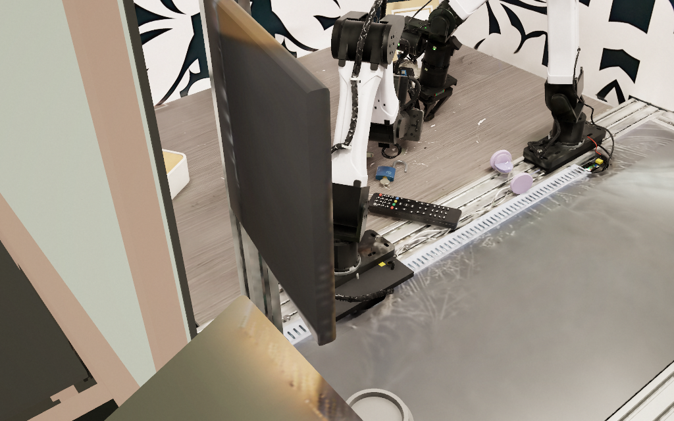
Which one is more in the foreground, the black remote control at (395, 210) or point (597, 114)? The black remote control at (395, 210) is closest.
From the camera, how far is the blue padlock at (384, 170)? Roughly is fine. It's roughly 5 ft from the lens.
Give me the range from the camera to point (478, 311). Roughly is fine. The camera is 4 ft from point (478, 311).
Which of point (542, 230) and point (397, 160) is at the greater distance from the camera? I'd go with point (397, 160).
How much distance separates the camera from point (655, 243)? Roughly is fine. Maybe 4 ft.
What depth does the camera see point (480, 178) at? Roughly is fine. Roughly 5 ft from the viewpoint.
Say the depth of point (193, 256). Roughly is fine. The camera is 4 ft from point (193, 256).
